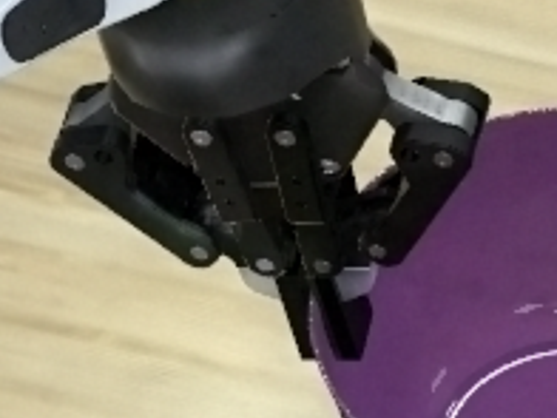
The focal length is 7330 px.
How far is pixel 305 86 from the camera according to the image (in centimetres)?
206.6

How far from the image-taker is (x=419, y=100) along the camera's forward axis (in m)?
2.075

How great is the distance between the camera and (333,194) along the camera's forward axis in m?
2.104

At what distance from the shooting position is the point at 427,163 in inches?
81.66

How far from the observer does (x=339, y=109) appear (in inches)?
81.50

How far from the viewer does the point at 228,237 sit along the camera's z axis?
2125 millimetres

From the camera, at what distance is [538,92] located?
230.0 centimetres
